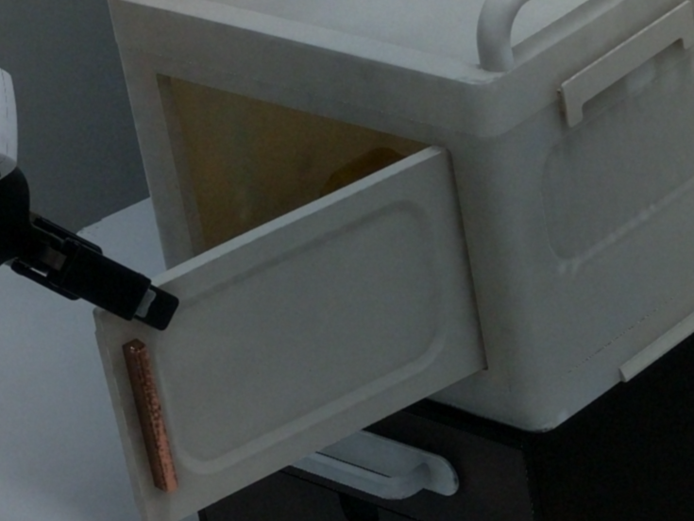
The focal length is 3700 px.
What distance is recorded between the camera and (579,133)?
2295 mm

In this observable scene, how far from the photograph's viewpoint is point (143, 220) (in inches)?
124.86

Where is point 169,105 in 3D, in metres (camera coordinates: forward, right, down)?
(2.455, -0.118, -0.103)

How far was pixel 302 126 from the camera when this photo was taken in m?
2.60

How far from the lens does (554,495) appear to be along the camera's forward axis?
2.35 metres

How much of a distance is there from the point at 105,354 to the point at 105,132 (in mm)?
1857

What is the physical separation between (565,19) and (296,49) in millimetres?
173

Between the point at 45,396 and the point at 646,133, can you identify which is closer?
the point at 646,133

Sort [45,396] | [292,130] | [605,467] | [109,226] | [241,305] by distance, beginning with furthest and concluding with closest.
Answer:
[109,226], [45,396], [292,130], [605,467], [241,305]

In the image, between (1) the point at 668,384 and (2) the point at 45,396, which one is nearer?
(1) the point at 668,384

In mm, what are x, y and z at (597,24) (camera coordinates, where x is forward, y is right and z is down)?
(2281, 154, -146)

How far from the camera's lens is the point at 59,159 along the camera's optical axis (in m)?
3.98

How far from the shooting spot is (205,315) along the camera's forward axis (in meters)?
2.20

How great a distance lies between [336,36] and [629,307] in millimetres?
257

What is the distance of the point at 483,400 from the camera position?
2351mm

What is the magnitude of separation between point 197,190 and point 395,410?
1.003 ft

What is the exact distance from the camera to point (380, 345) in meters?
2.29
